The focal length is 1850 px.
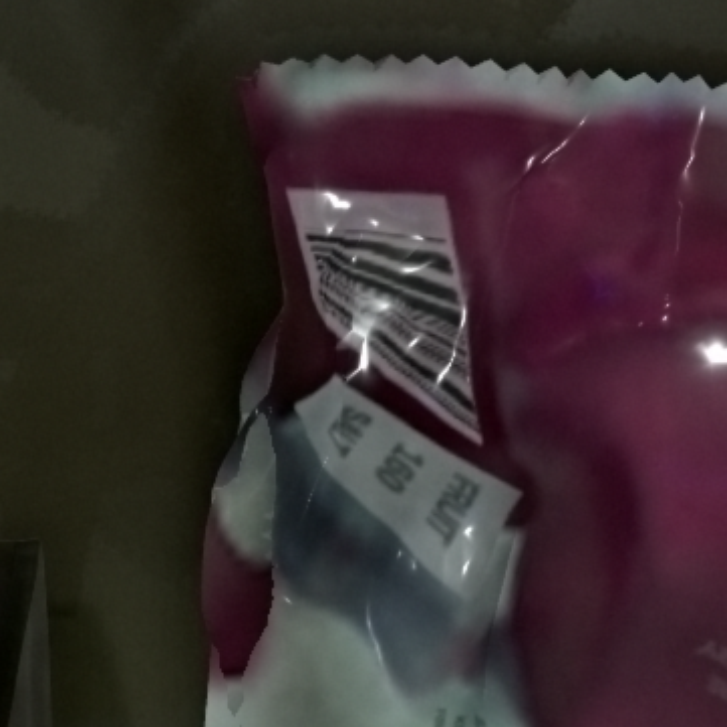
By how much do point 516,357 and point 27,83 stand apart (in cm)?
4.8

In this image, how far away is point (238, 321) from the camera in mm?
165

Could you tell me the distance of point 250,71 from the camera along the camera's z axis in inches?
6.24

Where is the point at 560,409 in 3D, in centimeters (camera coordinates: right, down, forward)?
(1.6, 0.4, 14.8)

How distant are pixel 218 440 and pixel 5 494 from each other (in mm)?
20

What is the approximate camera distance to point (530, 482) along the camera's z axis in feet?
0.51

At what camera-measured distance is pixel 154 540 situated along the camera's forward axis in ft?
0.56

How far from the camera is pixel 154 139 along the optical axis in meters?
0.16

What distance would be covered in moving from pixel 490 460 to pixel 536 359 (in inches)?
0.42

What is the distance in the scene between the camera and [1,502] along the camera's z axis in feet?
0.55

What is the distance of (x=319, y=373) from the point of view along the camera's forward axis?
0.16 m

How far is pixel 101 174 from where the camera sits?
0.525ft

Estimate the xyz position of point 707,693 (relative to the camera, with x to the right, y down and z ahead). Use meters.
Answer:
(0.028, 0.027, 0.152)

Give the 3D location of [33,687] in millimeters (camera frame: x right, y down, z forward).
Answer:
(-25, 25, 141)

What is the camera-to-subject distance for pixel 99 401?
16.6 centimetres
